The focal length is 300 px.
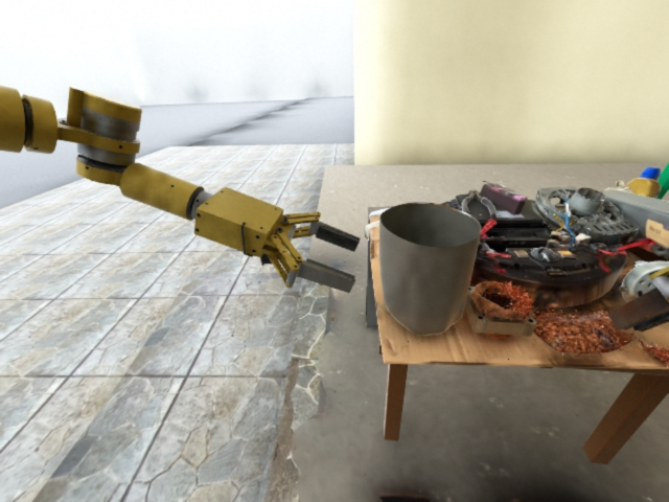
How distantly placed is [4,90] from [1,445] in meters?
1.065

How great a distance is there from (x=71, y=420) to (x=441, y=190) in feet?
7.288

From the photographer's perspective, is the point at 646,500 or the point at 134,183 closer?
the point at 134,183

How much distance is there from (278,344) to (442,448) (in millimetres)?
621

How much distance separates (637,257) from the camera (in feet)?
1.902

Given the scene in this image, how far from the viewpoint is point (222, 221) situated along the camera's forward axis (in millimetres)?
383

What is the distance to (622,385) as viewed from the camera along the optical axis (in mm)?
826

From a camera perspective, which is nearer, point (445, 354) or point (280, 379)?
point (445, 354)

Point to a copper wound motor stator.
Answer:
(497, 318)

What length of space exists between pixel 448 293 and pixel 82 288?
1758 mm

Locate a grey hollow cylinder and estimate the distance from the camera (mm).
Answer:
[419, 269], 359 mm

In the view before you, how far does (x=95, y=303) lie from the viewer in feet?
4.452

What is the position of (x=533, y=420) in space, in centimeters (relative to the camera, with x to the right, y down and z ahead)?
(49.9, 42.6, 75.4)

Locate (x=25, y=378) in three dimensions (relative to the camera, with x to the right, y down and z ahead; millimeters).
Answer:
(-1055, 434, 1027)

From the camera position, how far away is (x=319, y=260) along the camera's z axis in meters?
1.435

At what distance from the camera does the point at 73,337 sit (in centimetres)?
118.3

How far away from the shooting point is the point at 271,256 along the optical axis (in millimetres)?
403

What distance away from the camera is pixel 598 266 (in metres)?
0.456

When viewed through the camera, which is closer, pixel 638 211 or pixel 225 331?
pixel 638 211
